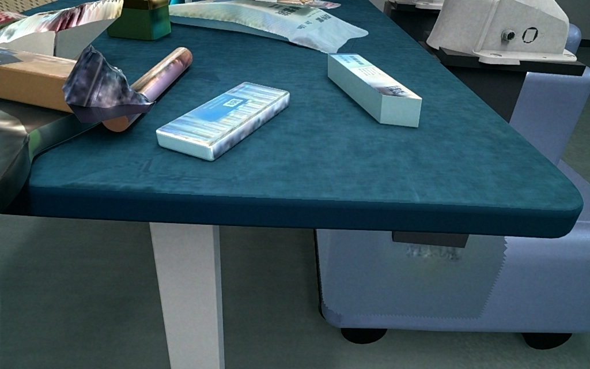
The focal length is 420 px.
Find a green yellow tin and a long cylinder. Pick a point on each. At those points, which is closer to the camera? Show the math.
Green yellow tin: at (128, 21), depth ~ 60.6 cm
Long cylinder: at (161, 72), depth ~ 43.0 cm
Comparison: 43.0 < 60.6
Closer: long cylinder
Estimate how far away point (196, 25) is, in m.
0.73
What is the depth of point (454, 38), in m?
0.64
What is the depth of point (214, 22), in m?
0.71
